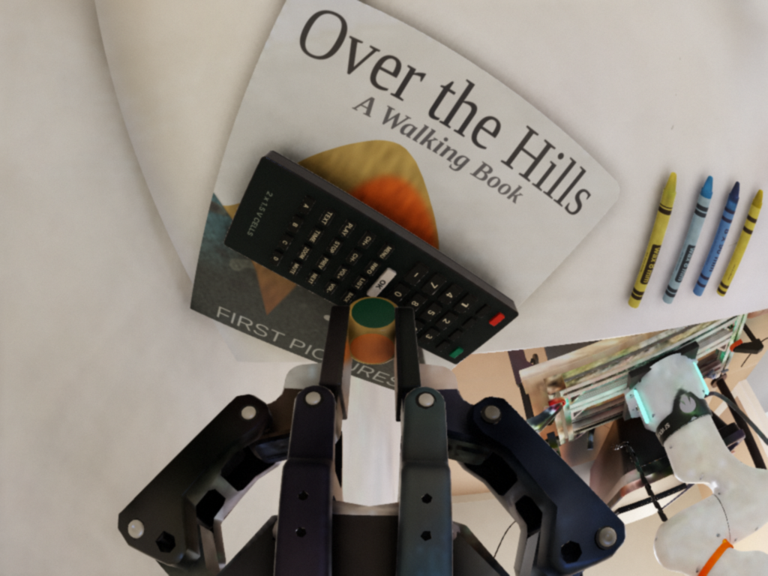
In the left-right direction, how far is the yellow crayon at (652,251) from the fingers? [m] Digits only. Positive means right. 0.157
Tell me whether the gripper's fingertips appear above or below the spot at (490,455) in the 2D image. above
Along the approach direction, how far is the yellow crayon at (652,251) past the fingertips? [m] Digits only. 0.038
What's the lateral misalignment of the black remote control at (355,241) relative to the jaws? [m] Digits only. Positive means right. -0.007
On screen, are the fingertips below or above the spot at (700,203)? below
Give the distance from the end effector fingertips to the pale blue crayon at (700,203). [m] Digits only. 0.194
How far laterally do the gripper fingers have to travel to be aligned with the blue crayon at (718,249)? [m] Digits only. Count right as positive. 0.219
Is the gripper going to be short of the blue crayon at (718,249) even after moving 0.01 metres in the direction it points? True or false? true
